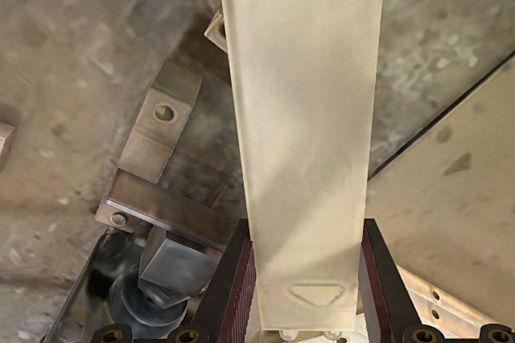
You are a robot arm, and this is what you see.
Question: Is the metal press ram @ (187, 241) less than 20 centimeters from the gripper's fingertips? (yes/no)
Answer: Yes.

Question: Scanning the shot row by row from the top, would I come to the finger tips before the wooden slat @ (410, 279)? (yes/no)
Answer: Yes.

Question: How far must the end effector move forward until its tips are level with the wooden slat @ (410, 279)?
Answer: 13.9 centimeters.

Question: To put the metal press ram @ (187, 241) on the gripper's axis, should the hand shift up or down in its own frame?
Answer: Down.

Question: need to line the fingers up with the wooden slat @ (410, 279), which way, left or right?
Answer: Right.

